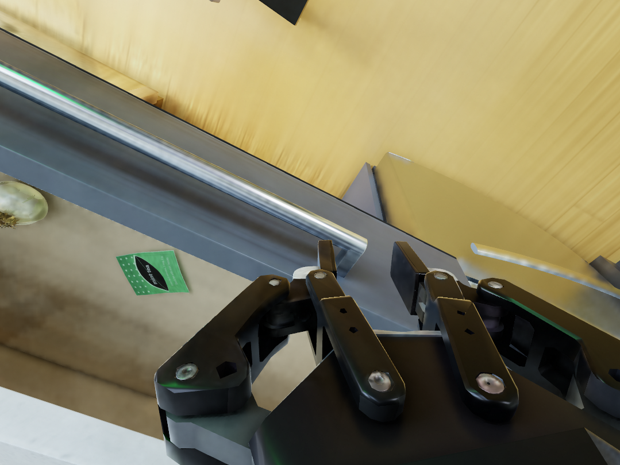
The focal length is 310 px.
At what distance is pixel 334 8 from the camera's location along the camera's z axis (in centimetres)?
82.3

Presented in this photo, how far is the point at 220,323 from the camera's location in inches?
3.85

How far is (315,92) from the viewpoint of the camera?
94.3 cm

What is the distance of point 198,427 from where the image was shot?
7.7cm

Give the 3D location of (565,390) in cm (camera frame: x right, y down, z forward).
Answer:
(8.0, 4.9, 10.1)

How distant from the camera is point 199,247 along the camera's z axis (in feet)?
0.70

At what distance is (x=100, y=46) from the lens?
92.1 cm

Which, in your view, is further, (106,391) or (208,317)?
(106,391)

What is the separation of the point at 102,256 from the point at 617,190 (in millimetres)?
1444

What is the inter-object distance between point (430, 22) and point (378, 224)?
76.9cm

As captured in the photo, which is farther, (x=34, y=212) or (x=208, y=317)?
(x=208, y=317)

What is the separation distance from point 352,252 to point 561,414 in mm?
164

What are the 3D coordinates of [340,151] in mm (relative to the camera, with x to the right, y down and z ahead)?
(102, -274, 1038)

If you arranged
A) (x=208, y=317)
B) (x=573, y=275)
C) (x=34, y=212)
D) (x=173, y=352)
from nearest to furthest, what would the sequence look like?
(x=34, y=212), (x=208, y=317), (x=173, y=352), (x=573, y=275)

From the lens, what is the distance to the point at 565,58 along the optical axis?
0.84 metres

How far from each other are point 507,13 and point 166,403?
110.3cm

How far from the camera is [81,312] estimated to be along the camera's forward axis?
47.5cm
